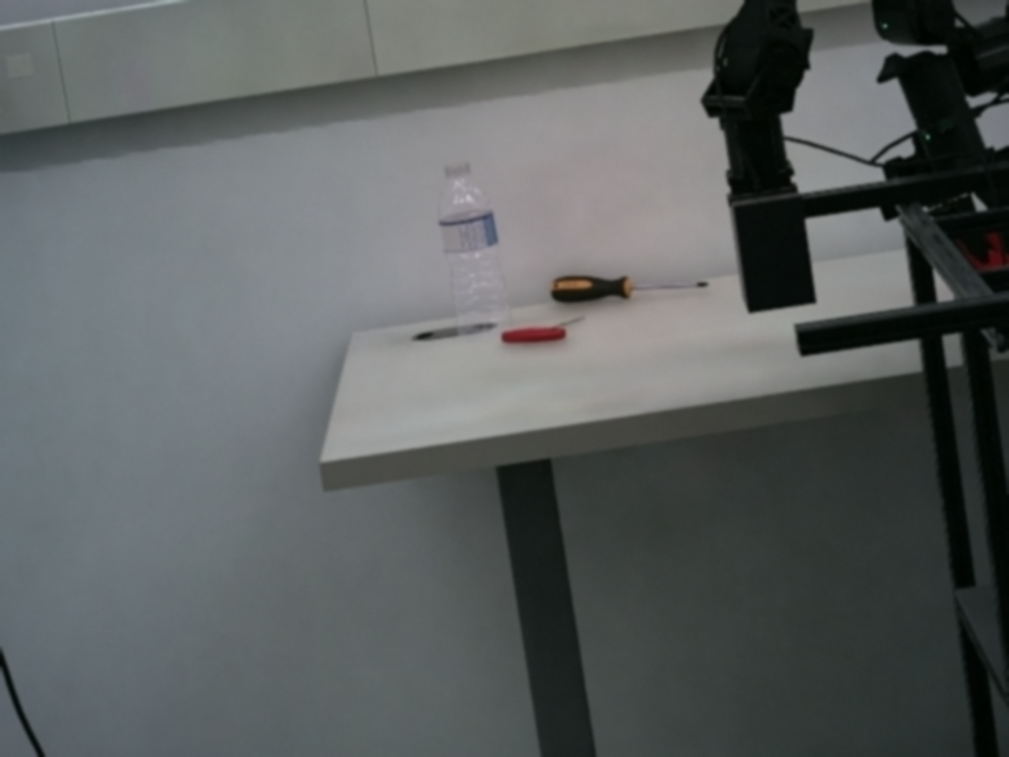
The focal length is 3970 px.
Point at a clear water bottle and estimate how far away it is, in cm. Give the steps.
Pixel: (461, 223)
Opposite edges: (458, 176), (487, 341)
Span in pixels = √((487 - 458)² + (341 - 176)²) = 168 px
Physical span ≈ 18.9 cm
Distance from the camera = focal length · physical span / span in pixels = 3970 · 18.9 / 168 = 446.6 cm
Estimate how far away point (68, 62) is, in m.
4.611
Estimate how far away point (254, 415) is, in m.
4.728
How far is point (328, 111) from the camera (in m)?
4.668
